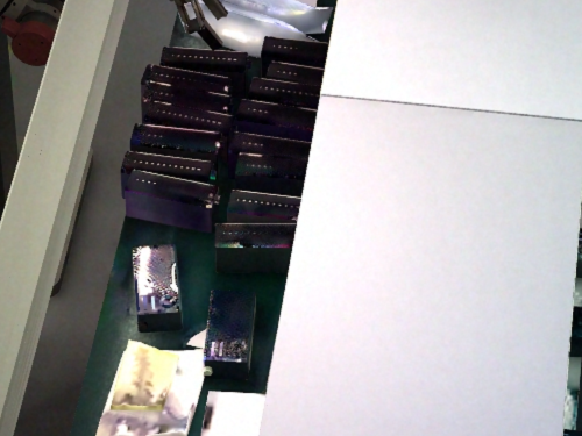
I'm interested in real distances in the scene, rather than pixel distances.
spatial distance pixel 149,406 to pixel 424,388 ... 2.4 feet
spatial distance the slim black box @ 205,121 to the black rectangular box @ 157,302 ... 1.3 feet
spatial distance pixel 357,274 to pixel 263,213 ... 2.4 feet
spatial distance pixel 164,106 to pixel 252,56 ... 0.8 feet
